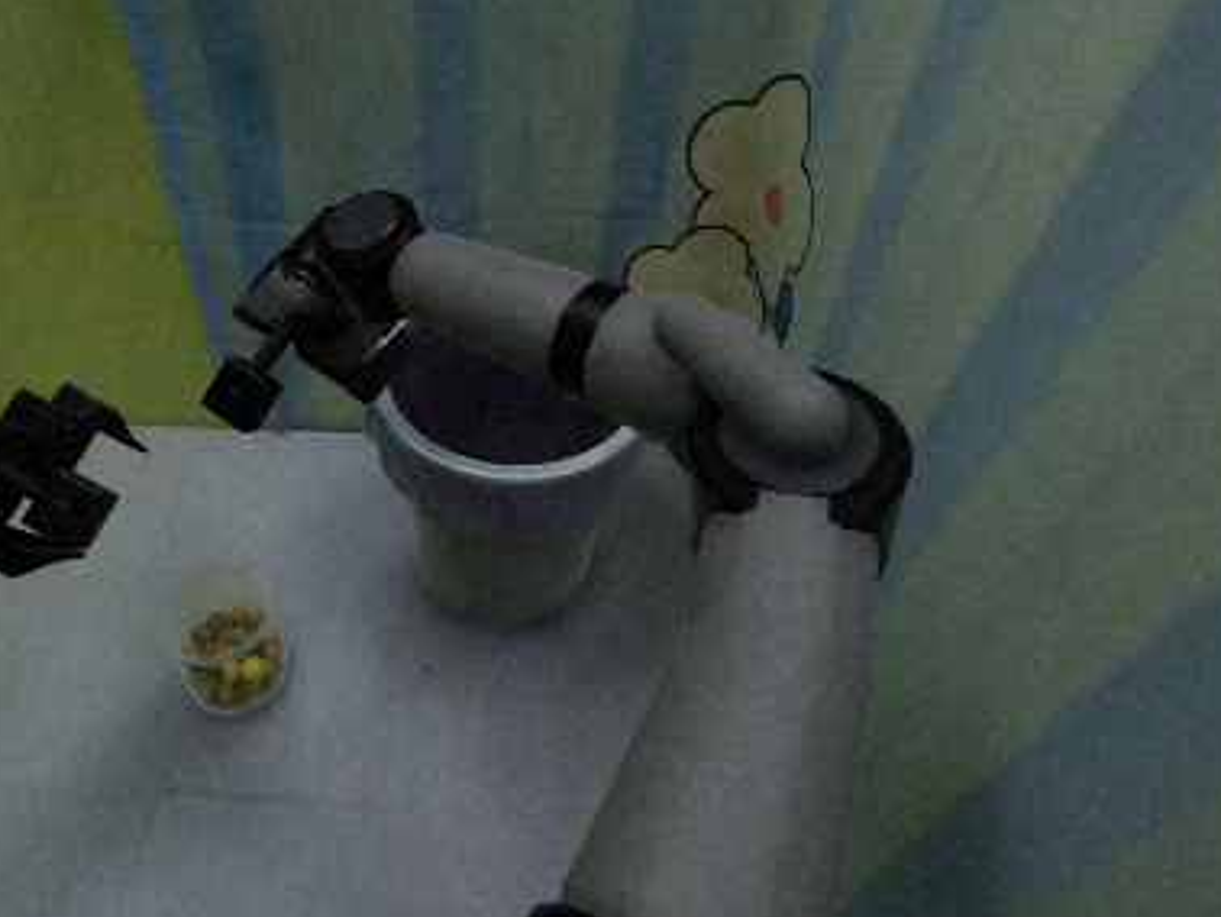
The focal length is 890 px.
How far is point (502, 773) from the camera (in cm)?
85.6
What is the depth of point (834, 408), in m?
0.335
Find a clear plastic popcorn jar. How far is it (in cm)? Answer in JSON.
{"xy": [237, 692], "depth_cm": 84.4}
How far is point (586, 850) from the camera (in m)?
0.263
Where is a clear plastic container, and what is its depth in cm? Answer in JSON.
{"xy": [230, 628], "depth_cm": 81.5}
